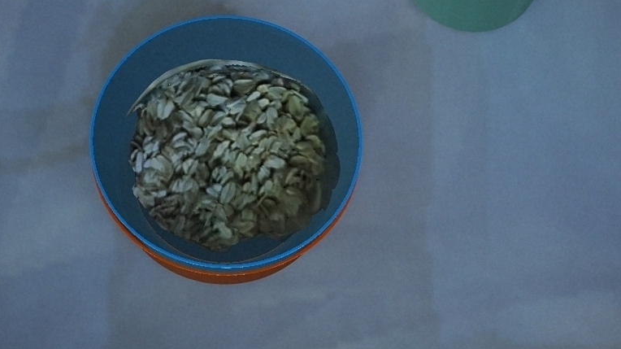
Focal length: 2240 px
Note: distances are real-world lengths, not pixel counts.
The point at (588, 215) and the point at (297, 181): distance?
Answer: Approx. 14.0 centimeters
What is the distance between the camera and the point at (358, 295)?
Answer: Approx. 101.5 centimeters
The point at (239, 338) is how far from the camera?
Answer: Approx. 100.5 centimeters
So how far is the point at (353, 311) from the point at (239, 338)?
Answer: Approx. 5.3 centimeters
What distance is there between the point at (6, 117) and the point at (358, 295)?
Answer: Approx. 18.4 centimeters
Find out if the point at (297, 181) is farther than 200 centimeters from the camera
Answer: No
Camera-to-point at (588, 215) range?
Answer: Approx. 103.7 centimeters
